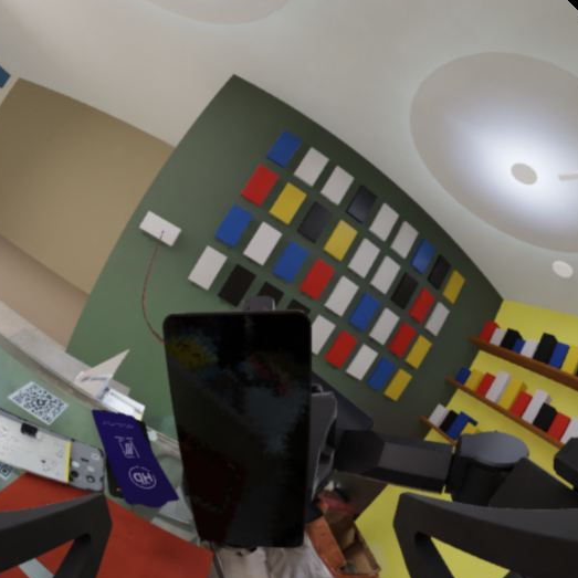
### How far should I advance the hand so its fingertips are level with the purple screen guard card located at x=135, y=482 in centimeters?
21.6 cm

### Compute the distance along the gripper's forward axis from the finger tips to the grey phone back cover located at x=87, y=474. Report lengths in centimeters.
18.3 cm

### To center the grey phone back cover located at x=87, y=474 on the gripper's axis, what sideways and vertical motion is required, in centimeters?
Left 17.3 cm, then down 11.5 cm

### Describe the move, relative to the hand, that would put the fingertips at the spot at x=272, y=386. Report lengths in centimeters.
Right 1.0 cm, then up 2.6 cm, then forward 6.9 cm

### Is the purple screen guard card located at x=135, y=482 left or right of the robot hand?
Left

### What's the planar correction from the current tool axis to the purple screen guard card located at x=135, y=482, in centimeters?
Left 13.2 cm, then down 13.7 cm

